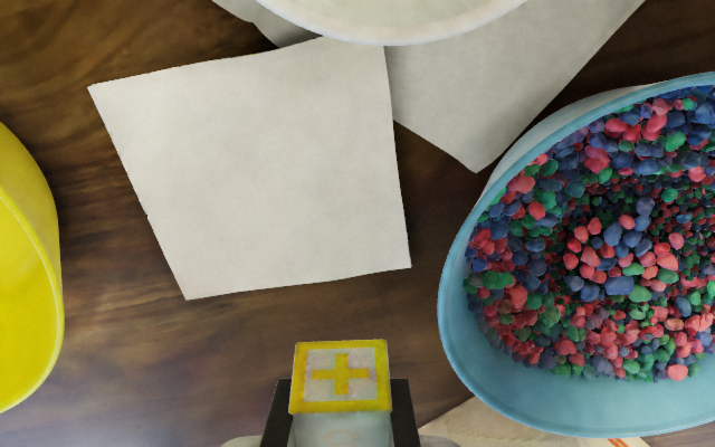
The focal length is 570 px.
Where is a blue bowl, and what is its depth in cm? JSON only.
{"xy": [558, 397], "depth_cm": 27.0}
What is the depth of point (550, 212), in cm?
22.9
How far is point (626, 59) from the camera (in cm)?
23.5
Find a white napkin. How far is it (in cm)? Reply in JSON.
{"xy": [323, 167], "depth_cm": 25.5}
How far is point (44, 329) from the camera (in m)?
0.25
